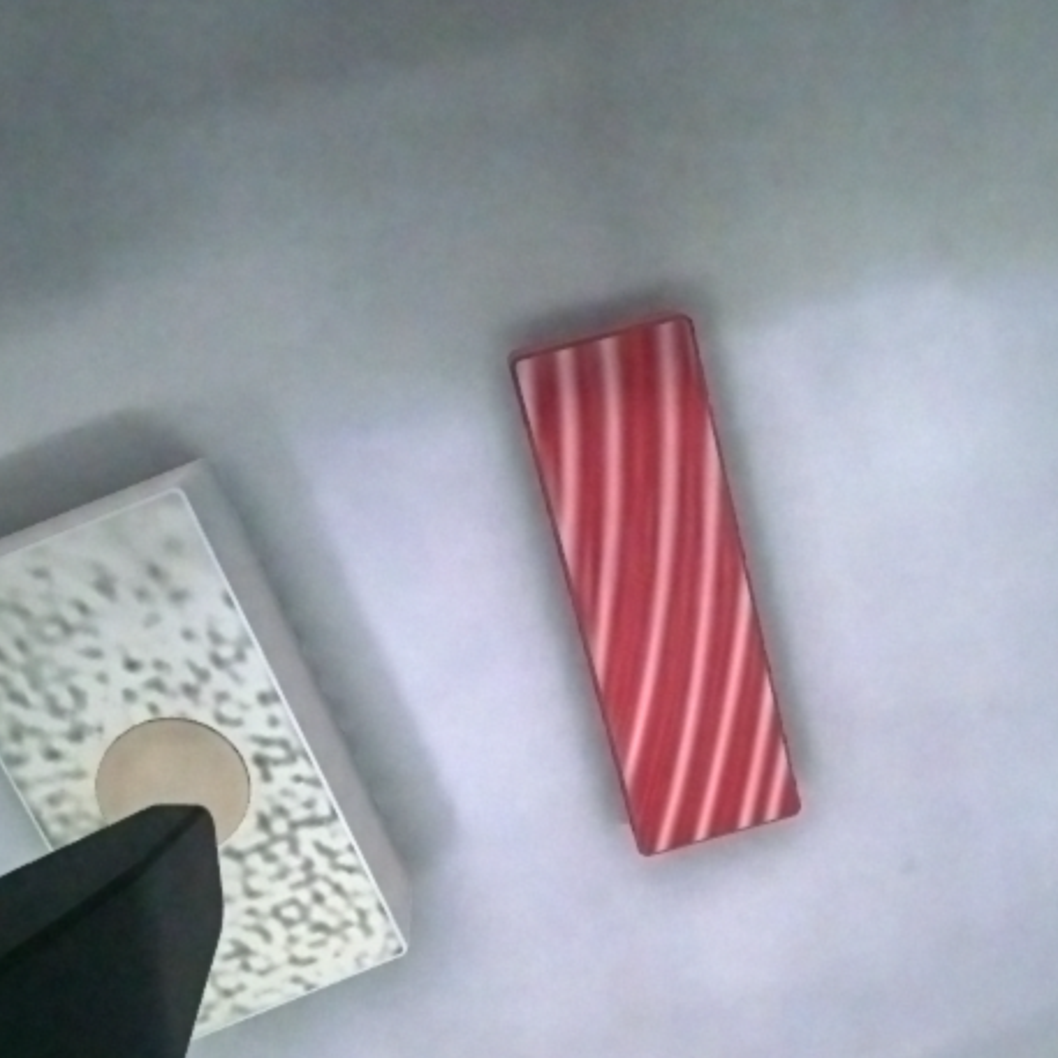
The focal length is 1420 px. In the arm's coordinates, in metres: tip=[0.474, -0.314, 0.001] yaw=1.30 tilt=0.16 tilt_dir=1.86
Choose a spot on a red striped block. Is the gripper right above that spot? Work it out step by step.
Red striped block: pixel (623, 383)
Going straight down, the gripper lands at: (634, 578)
Error right in the image ≈ -0.001 m
Error up in the image ≈ 0.027 m
Image right, in the arm's axes = (cos(yaw), sin(yaw)) = (cos(1.30), sin(1.30)) = (0.267, 0.964)
Image up, in the arm's axes = (-sin(yaw), cos(yaw)) = (-0.964, 0.267)
Move = error right × image right + error up × image up = -0.001 × (0.267, 0.964) + 0.027 × (-0.964, 0.267) = (-0.026, 0.006) m
Target = tip + move = (0.474, -0.314) + (-0.026, 0.006) = (0.448, -0.308) m
Length of the move = √((-0.026)² + 0.006²) = 0.027 m
Lined up (within 0.02 m)? 0.027 ≥ 0.02, so no
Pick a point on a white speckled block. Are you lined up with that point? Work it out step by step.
White speckled block: pixel (107, 691)
Going straight down, the gripper lands at: (634, 578)
Error right in the image ≈ -0.069 m
Error up in the image ≈ -0.010 m
Image right, in the arm's axes = (cos(yaw), sin(yaw)) = (cos(1.30), sin(1.30)) = (0.267, 0.964)
Image up, in the arm's axes = (-sin(yaw), cos(yaw)) = (-0.964, 0.267)
Move = error right × image right + error up × image up = -0.069 × (0.267, 0.964) + (-0.010) × (-0.964, 0.267) = (-0.009, -0.069) m
Target = tip + move = (0.474, -0.314) + (-0.009, -0.069) = (0.465, -0.383) m
Length of the move = √((-0.009)² + (-0.069)²) = 0.070 m
Lined up (within 0.02 m)? 0.070 ≥ 0.02, so no
